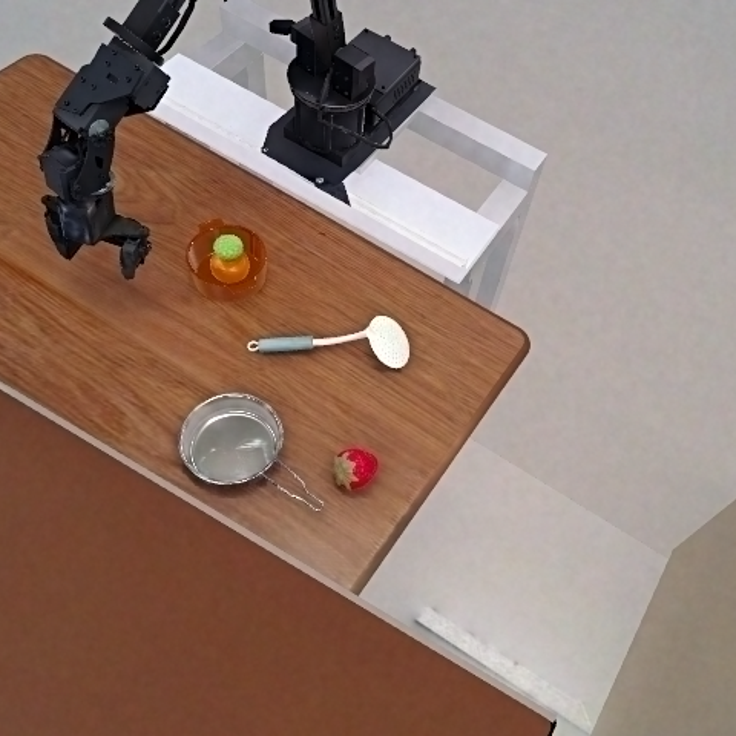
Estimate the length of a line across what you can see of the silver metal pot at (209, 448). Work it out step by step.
Real size ~ 8.3 cm
Edges: (247, 485), (267, 403)
Apparent size = sqrt((267 - 247)**2 + (485 - 403)**2) = 84 px
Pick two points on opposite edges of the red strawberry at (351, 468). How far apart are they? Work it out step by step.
Real size ~ 4.3 cm
Edges: (335, 477), (375, 457)
Apparent size = sqrt((375 - 335)**2 + (477 - 457)**2) = 45 px
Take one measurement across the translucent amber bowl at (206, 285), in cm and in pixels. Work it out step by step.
Real size ~ 8.6 cm
Edges: (187, 250), (265, 275)
Apparent size = sqrt((265 - 187)**2 + (275 - 250)**2) = 82 px
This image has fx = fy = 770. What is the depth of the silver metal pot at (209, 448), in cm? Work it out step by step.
Distance = focal length * real size / apparent size = 770 * 8.3 / 84 = 76.1 cm
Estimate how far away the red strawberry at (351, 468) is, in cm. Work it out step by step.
Distance = focal length * real size / apparent size = 770 * 4.3 / 45 = 73.6 cm
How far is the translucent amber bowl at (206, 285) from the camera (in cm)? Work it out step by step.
Distance = focal length * real size / apparent size = 770 * 8.6 / 82 = 80.8 cm
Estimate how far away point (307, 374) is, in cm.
81.8
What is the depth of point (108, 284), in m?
0.837
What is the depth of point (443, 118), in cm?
103.9
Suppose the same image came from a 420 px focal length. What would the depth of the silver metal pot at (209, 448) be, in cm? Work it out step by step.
Distance = focal length * real size / apparent size = 420 * 8.3 / 84 = 41.5 cm
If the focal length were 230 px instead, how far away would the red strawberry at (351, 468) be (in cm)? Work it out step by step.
Distance = focal length * real size / apparent size = 230 * 4.3 / 45 = 22.0 cm
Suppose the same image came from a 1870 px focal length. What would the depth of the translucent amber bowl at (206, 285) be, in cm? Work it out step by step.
Distance = focal length * real size / apparent size = 1870 * 8.6 / 82 = 196.1 cm
